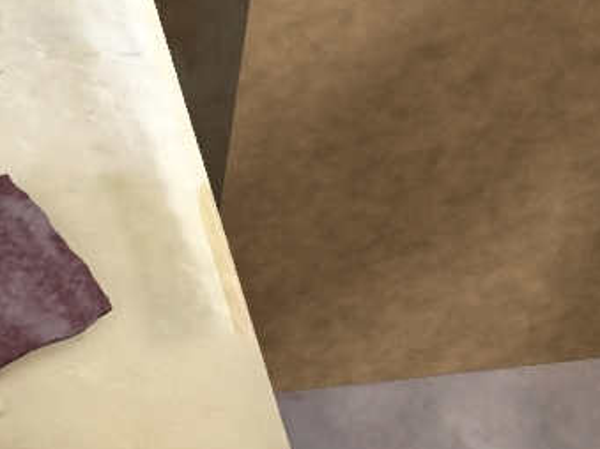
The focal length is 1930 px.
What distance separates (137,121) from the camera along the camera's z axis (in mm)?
573

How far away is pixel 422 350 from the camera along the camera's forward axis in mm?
1852

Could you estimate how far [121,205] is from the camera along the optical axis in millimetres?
548

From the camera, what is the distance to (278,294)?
5.701 feet

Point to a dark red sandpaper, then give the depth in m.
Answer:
[7, 255], 0.521 m

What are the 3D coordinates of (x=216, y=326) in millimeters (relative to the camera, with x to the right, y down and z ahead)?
(-23, 28, 523)

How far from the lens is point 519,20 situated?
1.555 m

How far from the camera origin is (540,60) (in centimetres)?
159.6

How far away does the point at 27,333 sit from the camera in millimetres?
506

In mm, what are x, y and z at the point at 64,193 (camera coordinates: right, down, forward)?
(-67, -9, 548)

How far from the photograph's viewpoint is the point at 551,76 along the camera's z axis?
1.613 meters
